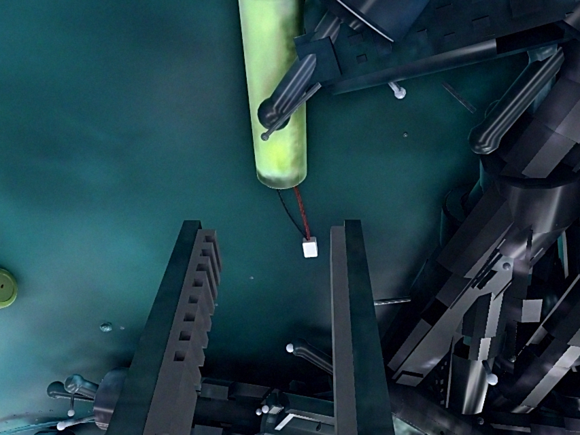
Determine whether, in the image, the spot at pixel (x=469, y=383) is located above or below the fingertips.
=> The spot at pixel (x=469, y=383) appears below the fingertips in the image.
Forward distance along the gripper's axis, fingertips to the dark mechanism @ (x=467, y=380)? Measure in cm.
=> Approx. 1.1 cm.
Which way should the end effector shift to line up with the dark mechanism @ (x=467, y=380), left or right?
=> That's right.
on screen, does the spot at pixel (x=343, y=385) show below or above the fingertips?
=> In the picture, the spot at pixel (x=343, y=385) is below the fingertips.
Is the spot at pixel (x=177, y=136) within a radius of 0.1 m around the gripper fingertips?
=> Yes.
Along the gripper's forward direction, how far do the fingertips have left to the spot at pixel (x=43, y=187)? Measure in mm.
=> Something like 41 mm.
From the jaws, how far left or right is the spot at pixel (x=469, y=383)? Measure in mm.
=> About 66 mm right, I think.
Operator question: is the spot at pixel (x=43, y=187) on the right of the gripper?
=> No.
